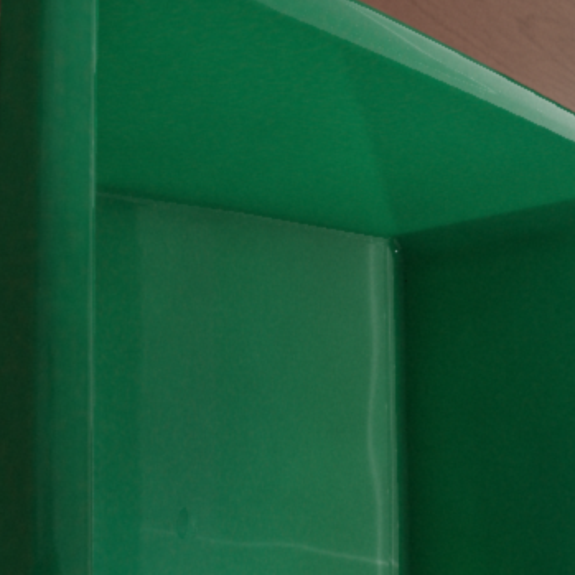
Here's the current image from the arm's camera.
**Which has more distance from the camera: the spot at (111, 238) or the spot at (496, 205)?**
the spot at (496, 205)

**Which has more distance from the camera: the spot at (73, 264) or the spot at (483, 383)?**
the spot at (483, 383)

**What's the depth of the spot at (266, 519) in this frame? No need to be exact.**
0.46 m

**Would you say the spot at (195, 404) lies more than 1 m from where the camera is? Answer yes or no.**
no

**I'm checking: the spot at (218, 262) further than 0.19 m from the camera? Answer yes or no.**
yes

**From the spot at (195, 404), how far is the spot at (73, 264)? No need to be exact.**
0.24 m

